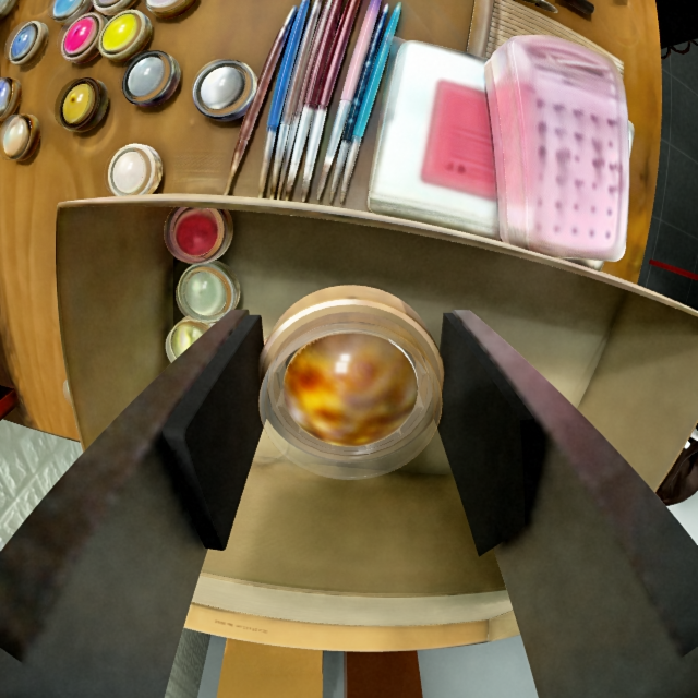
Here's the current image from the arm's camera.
Q: Which is closest to the camera between the amber glitter pot located at x=364, y=411 and the silver pot located at x=223, y=91?
A: amber glitter pot
Q: Check which of pixel x=549, y=96 and pixel x=299, y=131 is farther from the camera.
A: pixel x=299, y=131
Q: Please tell me the depth of pixel x=592, y=303 as seen from the camera. [mm] Just the number.
A: 223
Q: Depth to the pink drill bit box located at x=574, y=178, please. [mm] Just the number.
A: 128
